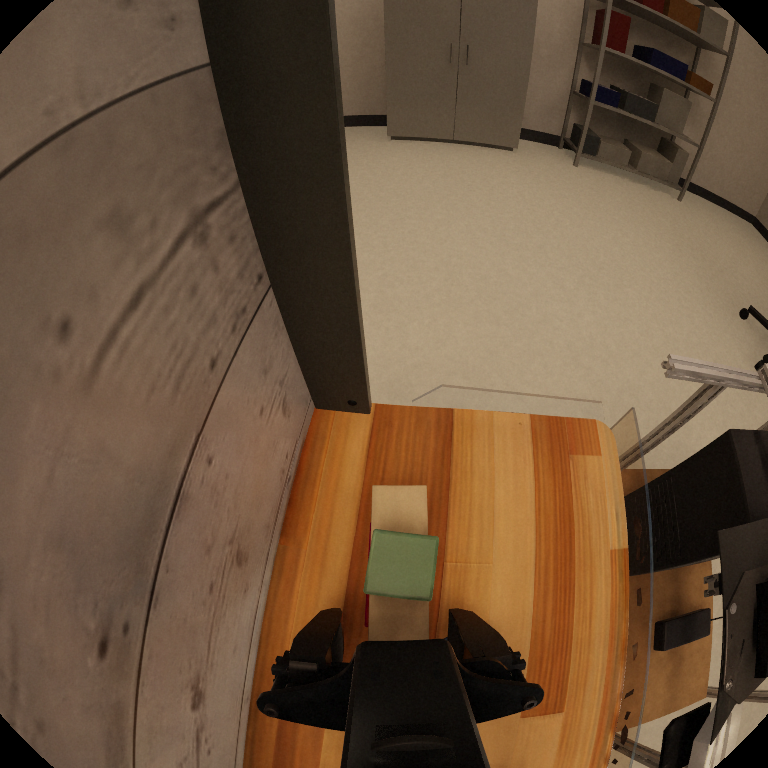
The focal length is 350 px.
axial distance tip to the spot at column 344, row 528 = 6 cm
the spot at column 344, row 528 up/down from approach axis (gripper frame) = up: 4 cm
the spot at column 362, row 546 distance along gripper axis = 6 cm
the spot at column 516, row 431 L/R of the gripper = right
the spot at column 344, row 528 lateral position vs fingertips = left: 3 cm
